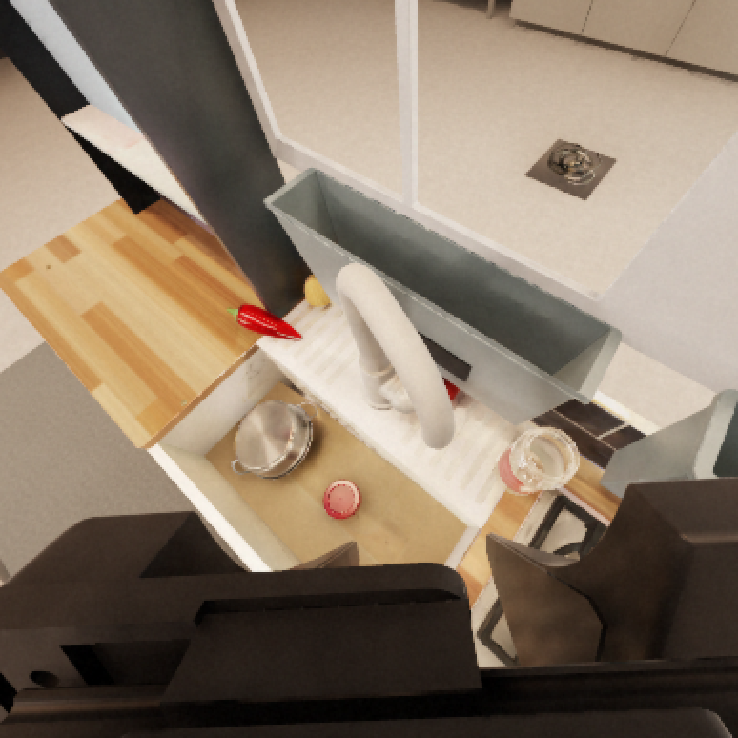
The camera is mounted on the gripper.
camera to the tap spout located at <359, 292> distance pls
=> 15.4 cm
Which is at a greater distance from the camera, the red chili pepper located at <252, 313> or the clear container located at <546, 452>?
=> the red chili pepper
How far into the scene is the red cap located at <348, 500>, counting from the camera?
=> 40.4 cm
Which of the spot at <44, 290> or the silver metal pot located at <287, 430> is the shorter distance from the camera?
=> the silver metal pot located at <287, 430>
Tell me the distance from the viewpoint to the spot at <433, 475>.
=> 32.4 cm
